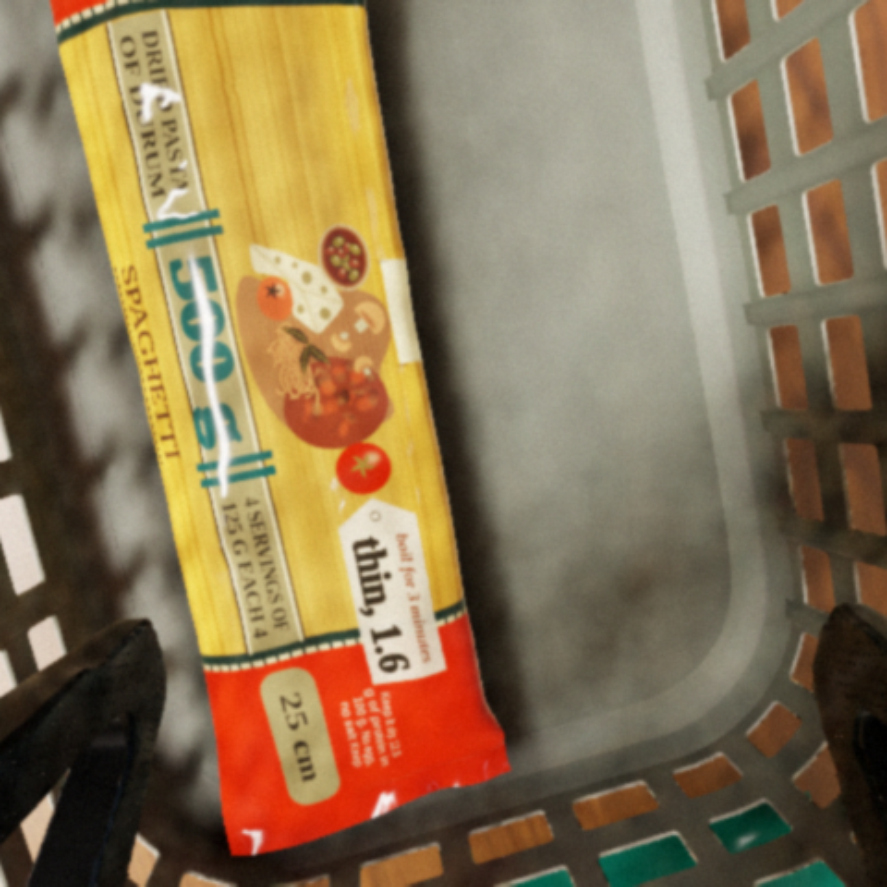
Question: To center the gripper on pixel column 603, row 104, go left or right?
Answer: right

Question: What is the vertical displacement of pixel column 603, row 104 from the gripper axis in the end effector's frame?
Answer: 7.0 cm up

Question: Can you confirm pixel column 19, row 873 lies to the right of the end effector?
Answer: no

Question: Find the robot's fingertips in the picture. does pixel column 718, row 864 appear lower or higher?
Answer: lower

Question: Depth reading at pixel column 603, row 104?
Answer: 22.1 cm

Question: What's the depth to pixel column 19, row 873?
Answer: 15.7 cm

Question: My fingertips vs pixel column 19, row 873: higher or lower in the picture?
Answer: higher

